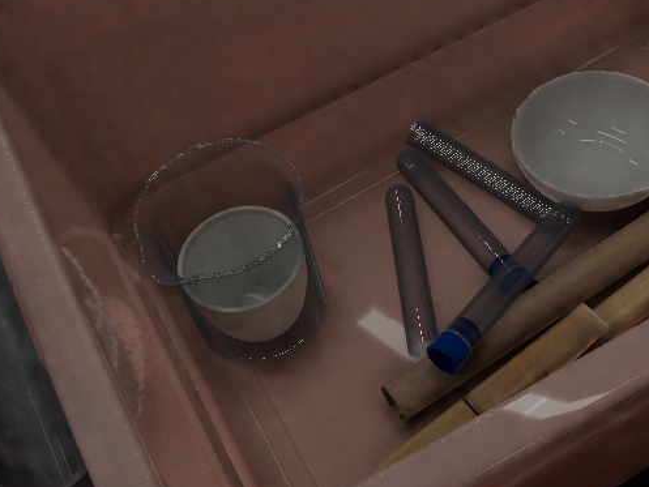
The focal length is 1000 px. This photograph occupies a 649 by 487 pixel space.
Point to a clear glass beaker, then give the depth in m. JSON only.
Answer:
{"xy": [250, 302], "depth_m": 0.334}

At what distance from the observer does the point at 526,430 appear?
191 millimetres

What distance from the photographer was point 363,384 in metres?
0.361

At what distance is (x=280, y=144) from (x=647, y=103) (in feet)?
0.486

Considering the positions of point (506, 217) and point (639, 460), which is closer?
point (639, 460)

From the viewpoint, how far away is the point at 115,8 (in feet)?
1.059

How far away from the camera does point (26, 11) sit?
309 mm

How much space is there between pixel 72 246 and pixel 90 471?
8.0 centimetres

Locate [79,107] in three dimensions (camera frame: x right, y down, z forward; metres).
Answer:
(-0.083, -0.046, 0.341)

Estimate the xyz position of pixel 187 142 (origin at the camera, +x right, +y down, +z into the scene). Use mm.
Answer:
(-51, -37, 374)

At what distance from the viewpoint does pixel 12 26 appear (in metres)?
0.308

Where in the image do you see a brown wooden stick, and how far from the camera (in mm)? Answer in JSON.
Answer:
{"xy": [421, 375], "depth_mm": 344}

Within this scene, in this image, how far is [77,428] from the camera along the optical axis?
20.8cm

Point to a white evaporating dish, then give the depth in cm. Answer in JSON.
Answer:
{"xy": [633, 141], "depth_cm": 39.9}

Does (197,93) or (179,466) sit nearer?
(179,466)

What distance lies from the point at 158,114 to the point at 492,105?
0.483 ft

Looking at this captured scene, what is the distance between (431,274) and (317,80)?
0.284 ft

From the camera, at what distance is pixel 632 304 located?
13.92 inches

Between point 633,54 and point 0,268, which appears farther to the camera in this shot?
point 633,54

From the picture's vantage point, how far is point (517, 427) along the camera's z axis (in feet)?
0.628

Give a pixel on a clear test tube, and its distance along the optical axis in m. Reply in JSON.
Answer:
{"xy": [414, 328], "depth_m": 0.359}
